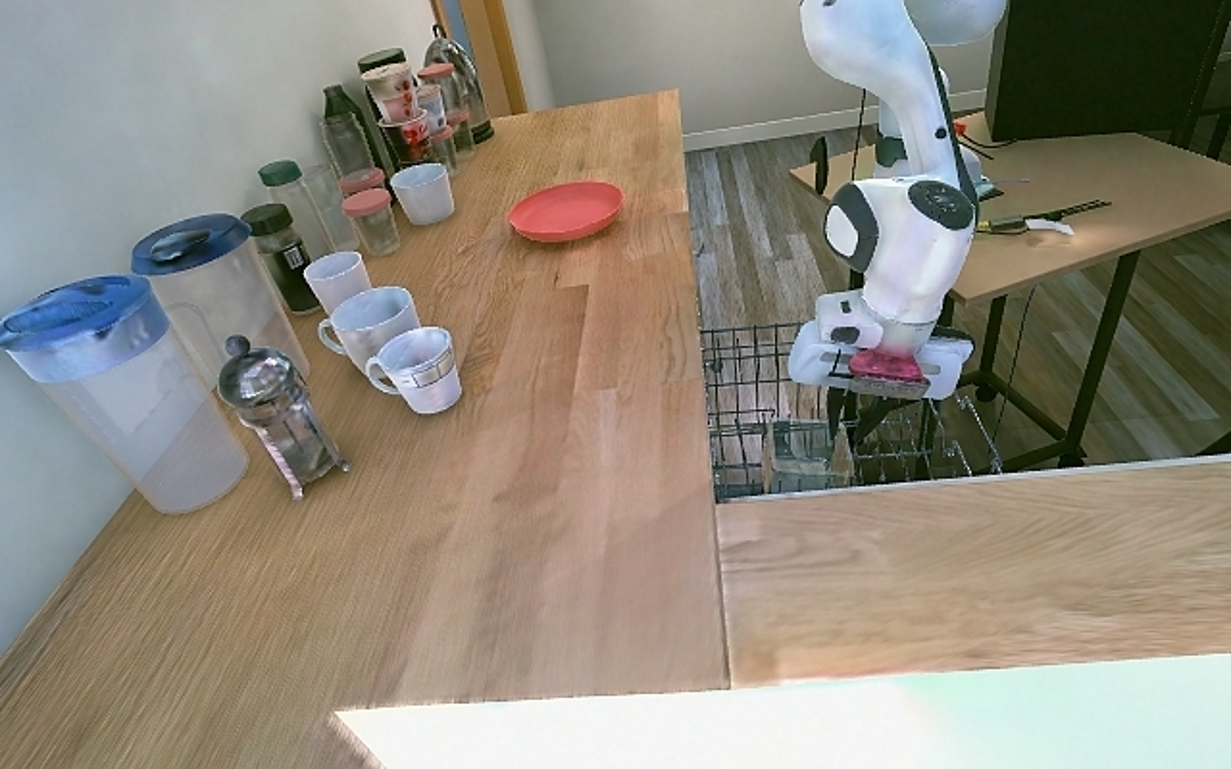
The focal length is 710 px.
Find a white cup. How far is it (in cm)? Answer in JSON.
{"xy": [424, 387], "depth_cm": 79.9}
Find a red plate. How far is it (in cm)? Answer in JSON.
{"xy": [568, 214], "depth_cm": 120.9}
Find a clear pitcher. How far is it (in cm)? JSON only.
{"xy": [120, 375], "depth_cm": 65.7}
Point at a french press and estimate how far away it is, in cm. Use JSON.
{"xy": [289, 423], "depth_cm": 71.0}
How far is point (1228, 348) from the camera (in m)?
1.984
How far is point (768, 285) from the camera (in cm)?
265.0
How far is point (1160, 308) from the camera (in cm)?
216.9
